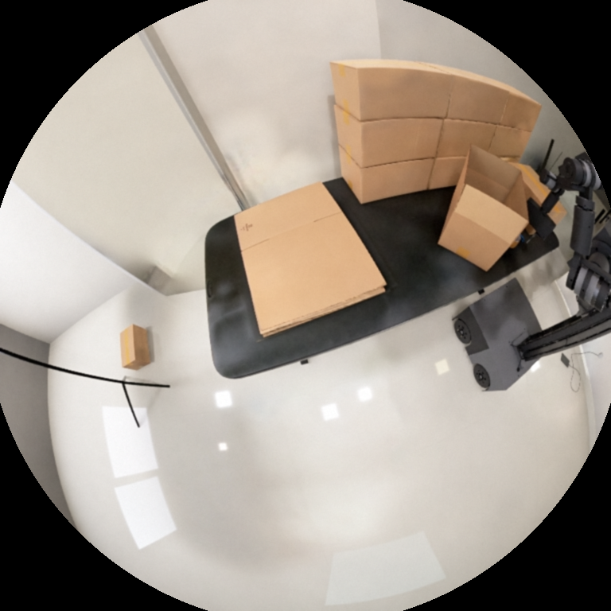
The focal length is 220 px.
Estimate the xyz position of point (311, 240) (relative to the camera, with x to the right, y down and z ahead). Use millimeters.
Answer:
(22, -243, 805)

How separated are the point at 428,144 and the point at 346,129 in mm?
333

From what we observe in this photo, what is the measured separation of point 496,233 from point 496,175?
0.36m

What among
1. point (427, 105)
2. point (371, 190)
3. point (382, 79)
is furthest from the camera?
point (371, 190)

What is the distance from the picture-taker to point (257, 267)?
2.640 ft

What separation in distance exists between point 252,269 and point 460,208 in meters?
0.77

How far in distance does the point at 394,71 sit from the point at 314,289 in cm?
78.0

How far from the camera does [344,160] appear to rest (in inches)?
32.55

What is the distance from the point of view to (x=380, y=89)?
1.353 feet

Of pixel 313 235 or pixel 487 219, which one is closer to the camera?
pixel 487 219

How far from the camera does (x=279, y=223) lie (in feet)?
2.85

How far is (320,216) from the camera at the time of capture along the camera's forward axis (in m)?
0.84

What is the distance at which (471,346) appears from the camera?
1.13 m

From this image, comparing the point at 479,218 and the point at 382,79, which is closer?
the point at 382,79

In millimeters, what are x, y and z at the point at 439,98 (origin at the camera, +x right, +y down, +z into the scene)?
(464, -717, 417)

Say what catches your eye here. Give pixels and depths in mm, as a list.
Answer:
- flat carton (305, 234): 822 mm
- stacked brown box (412, 139): 593 mm
- open brown cardboard box (480, 229): 547 mm

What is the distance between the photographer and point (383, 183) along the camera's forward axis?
791mm

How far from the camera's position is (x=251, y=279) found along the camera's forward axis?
31.06 inches
